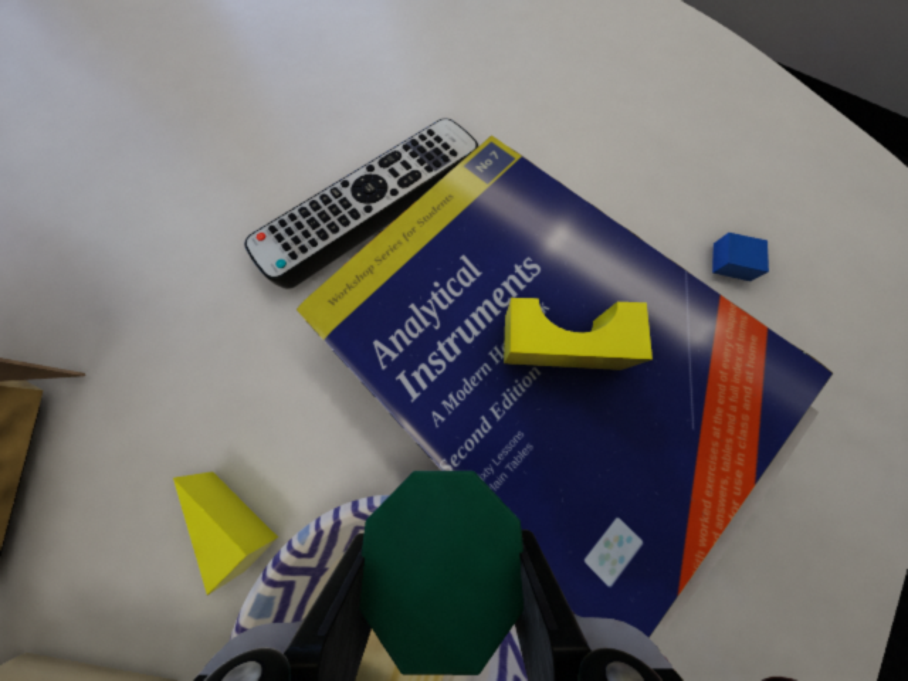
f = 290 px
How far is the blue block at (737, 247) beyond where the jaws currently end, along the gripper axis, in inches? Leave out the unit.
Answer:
4.8
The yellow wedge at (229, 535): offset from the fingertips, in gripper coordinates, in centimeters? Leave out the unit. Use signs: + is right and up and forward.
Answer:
(-11.8, -3.2, 7.9)
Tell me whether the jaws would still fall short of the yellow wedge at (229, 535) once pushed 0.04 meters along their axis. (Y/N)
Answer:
Y
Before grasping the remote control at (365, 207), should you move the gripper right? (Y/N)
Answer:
N
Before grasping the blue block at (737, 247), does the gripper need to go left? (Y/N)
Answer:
N
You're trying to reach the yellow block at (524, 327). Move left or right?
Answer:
right
